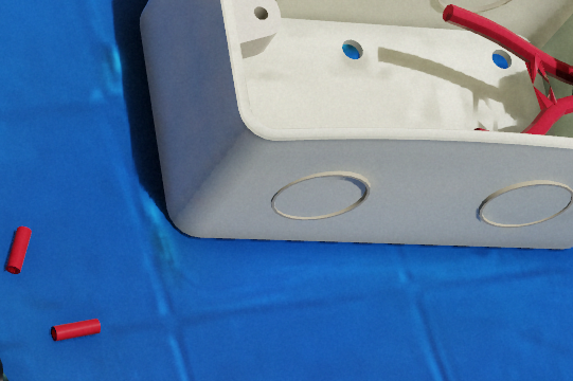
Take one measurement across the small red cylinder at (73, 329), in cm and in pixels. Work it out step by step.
Physical size ≈ 1.0 cm
Endpoints: (50, 334), (100, 325)
Size in pixels = √((100 − 50)² + (334 − 325)²) = 51 px
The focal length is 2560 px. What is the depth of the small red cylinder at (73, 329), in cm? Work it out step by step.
Depth = focal length × physical size / size in pixels = 2560 × 1.0 / 51 = 50.2 cm
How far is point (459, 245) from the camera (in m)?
0.557
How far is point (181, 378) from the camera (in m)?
0.518
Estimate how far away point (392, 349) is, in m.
0.541
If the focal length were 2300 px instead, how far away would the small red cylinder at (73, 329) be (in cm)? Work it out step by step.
Depth = focal length × physical size / size in pixels = 2300 × 1.0 / 51 = 45.1 cm
